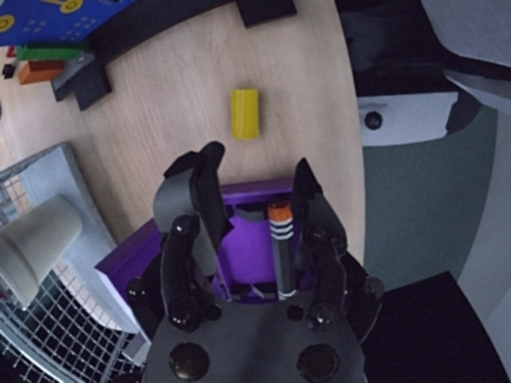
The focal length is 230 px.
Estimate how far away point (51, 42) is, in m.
0.10
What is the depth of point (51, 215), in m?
0.19
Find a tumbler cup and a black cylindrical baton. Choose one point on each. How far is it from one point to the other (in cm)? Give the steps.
Tumbler cup: pixel (18, 250), depth ≈ 13.3 cm
Black cylindrical baton: pixel (286, 259), depth ≈ 22.4 cm
Gap across the image ≈ 27.1 cm
Depth gap = 22.4 - 13.3 = 9.1 cm
Distance = √(gap across the image² + depth gap²) = √(27.1² + 9.1²) = 28.6 cm
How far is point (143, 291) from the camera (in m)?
0.07
